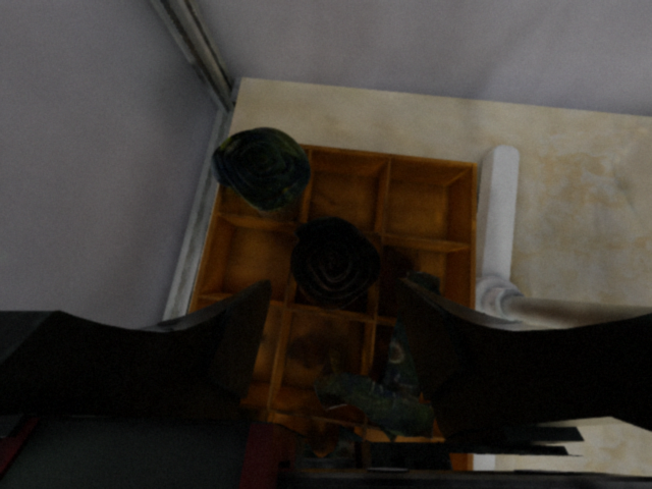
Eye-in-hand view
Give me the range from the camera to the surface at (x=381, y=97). 297 millimetres.
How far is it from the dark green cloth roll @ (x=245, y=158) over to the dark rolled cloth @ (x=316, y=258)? 114 millimetres.
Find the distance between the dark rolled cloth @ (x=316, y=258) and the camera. 187 millimetres.
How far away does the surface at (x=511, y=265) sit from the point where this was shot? 252 millimetres.
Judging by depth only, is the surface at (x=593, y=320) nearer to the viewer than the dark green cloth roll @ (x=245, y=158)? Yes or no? Yes.
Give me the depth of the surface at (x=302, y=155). 203 millimetres.
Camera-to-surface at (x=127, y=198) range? 226 millimetres.
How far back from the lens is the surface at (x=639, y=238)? 254 millimetres.
